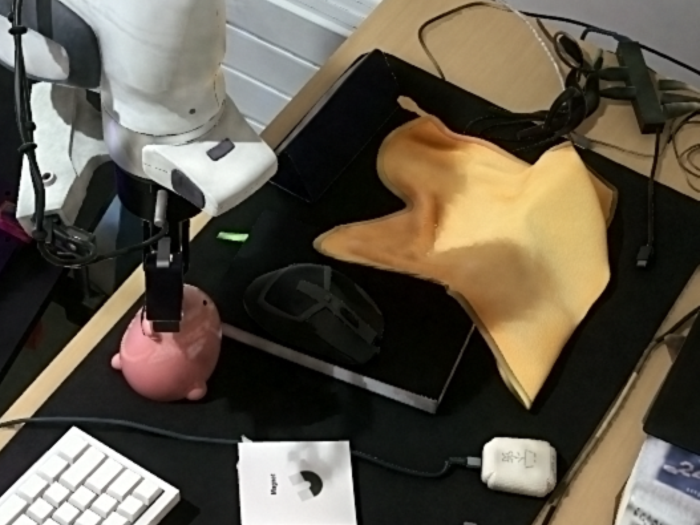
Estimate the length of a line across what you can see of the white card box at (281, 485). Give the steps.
Real size ≈ 9.3 cm
Edges: (239, 488), (351, 481)
Size in pixels = √((351 − 239)² + (488 − 481)²) = 112 px
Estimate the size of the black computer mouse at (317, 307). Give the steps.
Real size ≈ 12.2 cm
Edges: (251, 284), (383, 330)
Size in pixels = √((383 − 251)² + (330 − 284)²) = 140 px
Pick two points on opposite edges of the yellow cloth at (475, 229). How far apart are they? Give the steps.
Real size ≈ 24.6 cm
Edges: (377, 168), (593, 303)
Size in pixels = √((593 − 377)² + (303 − 168)²) = 255 px
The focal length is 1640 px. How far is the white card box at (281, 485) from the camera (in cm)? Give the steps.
Depth = focal length × real size ÷ size in pixels = 1640 × 9.3 ÷ 112 = 136.2 cm
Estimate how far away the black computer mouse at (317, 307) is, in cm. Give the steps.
Depth = focal length × real size ÷ size in pixels = 1640 × 12.2 ÷ 140 = 142.9 cm
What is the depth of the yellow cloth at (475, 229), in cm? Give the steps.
Depth = focal length × real size ÷ size in pixels = 1640 × 24.6 ÷ 255 = 158.2 cm
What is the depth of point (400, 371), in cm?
140.8
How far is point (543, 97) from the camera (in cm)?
165.0
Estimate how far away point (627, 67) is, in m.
1.657
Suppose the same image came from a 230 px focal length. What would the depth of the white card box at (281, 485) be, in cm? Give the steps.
Depth = focal length × real size ÷ size in pixels = 230 × 9.3 ÷ 112 = 19.1 cm
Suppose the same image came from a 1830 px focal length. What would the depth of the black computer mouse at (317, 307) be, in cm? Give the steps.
Depth = focal length × real size ÷ size in pixels = 1830 × 12.2 ÷ 140 = 159.5 cm
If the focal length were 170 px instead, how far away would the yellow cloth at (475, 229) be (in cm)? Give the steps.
Depth = focal length × real size ÷ size in pixels = 170 × 24.6 ÷ 255 = 16.4 cm
